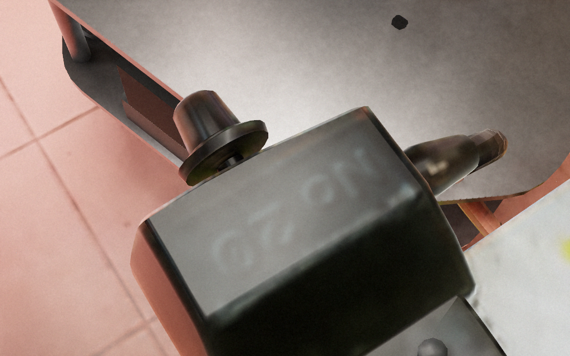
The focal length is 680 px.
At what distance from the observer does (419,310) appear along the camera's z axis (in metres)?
0.241

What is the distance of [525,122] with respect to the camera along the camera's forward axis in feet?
1.714

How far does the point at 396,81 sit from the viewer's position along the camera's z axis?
527 mm

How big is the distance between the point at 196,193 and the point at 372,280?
0.067 metres

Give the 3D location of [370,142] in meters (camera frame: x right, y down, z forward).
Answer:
(0.030, -0.012, 0.239)

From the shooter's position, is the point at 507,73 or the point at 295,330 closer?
the point at 295,330

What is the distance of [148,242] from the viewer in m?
0.221

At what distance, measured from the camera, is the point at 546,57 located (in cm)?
54.5

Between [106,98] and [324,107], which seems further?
[106,98]

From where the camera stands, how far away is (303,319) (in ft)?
0.735

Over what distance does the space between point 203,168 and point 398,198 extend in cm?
7.2

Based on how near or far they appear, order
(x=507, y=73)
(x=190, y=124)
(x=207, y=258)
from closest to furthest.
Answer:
(x=207, y=258), (x=190, y=124), (x=507, y=73)

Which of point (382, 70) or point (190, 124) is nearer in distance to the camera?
point (190, 124)

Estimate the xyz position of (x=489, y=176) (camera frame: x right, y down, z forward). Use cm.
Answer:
(15.2, -0.1, 50.4)

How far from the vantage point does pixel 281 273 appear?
21.9 centimetres

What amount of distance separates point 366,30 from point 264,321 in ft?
1.212

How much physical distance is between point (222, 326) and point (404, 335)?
0.067 m

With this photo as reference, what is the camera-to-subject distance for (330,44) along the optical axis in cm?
53.5

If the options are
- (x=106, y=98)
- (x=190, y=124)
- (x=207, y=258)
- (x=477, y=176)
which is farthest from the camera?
(x=106, y=98)

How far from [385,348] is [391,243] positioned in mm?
37

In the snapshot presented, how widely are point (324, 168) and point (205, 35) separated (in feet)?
1.063

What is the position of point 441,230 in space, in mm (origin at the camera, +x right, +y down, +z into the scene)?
(55, 18, 239)

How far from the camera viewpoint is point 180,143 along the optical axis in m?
0.635
